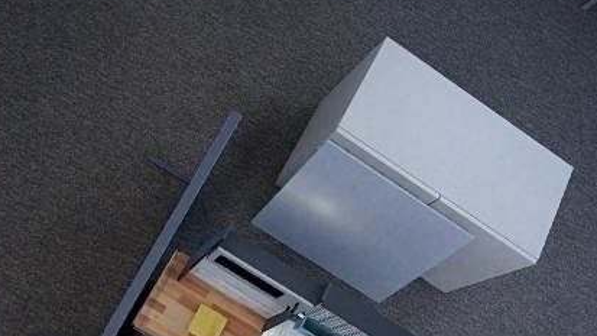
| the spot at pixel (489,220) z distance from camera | 299 cm. |
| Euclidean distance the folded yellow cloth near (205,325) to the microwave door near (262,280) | 45 cm. |
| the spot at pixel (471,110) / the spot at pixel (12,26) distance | 183 cm. |
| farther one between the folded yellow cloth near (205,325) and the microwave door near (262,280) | The folded yellow cloth. |
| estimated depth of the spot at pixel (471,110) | 310 cm. |
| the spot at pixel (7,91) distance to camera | 326 cm. |
